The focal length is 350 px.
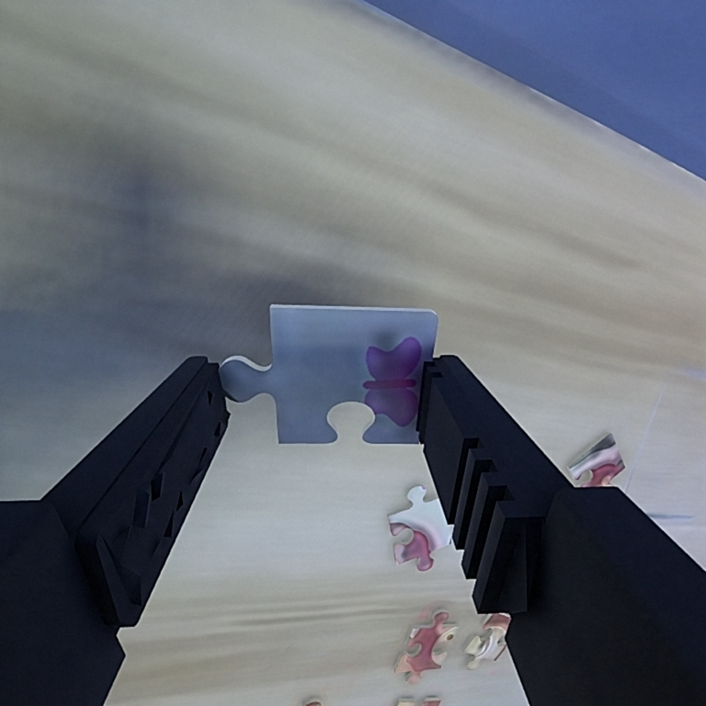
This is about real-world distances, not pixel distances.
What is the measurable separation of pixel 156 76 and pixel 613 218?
0.175 metres

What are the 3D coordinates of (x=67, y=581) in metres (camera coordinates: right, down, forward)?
(-0.026, 0.020, 0.031)

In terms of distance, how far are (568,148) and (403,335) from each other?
0.128 metres

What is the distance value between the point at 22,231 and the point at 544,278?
0.591 feet

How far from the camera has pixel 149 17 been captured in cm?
9.1

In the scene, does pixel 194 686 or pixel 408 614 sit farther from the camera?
pixel 408 614

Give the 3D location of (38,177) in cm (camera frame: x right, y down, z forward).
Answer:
(-8.5, -4.7, 9.4)

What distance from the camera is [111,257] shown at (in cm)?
10.3

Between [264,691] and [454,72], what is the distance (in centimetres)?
27.3

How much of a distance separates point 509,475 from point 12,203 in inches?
5.28

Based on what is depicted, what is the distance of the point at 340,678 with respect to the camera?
17.9 centimetres

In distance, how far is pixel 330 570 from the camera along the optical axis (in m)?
0.158

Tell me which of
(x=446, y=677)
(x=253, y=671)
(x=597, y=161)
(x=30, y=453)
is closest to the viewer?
(x=30, y=453)

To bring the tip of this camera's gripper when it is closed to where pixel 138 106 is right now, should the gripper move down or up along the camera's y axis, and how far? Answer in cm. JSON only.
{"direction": "up", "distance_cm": 7.6}

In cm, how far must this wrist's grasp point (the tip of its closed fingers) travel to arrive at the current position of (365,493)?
9.8

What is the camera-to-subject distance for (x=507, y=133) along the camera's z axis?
126 mm

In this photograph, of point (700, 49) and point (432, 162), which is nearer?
point (700, 49)

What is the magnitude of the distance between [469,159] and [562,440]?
14.1cm

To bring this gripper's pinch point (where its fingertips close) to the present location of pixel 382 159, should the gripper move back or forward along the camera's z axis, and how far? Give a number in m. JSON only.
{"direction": "forward", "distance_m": 0.047}

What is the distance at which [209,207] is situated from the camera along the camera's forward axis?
0.106 meters

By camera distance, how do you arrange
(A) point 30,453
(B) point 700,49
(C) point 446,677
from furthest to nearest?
(C) point 446,677 → (A) point 30,453 → (B) point 700,49

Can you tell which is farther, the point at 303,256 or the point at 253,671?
the point at 253,671

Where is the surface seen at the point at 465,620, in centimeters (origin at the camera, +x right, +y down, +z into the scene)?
(6.3, 15.0, 19.3)

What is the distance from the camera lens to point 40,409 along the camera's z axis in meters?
0.109

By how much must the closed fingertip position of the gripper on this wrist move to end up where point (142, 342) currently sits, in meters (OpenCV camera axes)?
(-0.063, -0.011, 0.042)

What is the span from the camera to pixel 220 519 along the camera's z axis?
0.446 ft

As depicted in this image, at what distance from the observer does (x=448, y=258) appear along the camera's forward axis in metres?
0.132
